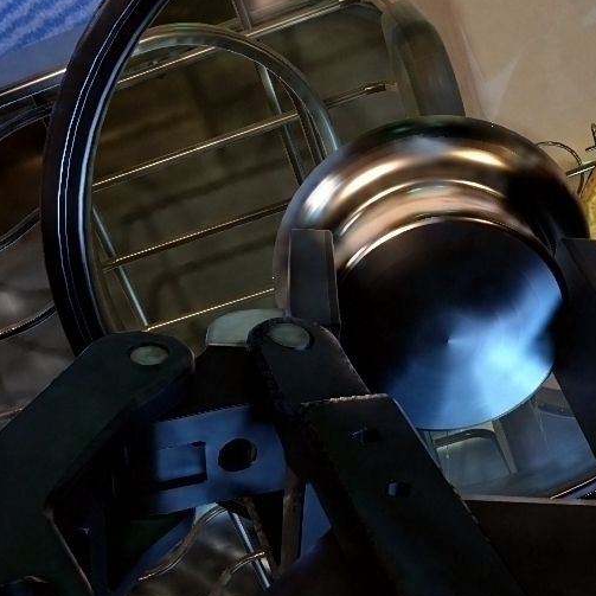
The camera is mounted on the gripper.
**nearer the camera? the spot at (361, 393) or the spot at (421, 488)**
the spot at (421, 488)

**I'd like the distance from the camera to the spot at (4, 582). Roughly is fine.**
~8 centimeters

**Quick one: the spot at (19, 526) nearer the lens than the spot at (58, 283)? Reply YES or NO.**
YES

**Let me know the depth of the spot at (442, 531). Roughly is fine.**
~9 centimeters

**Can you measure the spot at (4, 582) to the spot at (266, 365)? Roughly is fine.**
~5 centimeters

